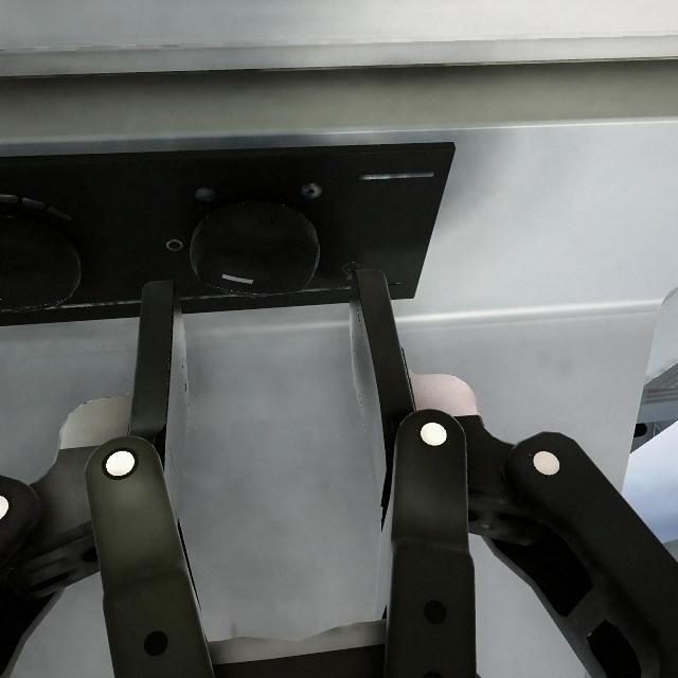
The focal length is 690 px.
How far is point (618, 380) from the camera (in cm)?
19.5
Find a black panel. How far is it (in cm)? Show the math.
Pixel: (277, 234)
Edge pixels: (190, 248), (319, 248)
Span in the image = 319 - 190 = 129 px
Physical span: about 2.7 cm
Distance = focal length * physical span / span in the image = 690 * 2.7 / 129 = 14.4 cm
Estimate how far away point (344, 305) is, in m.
0.180
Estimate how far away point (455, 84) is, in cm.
13.7
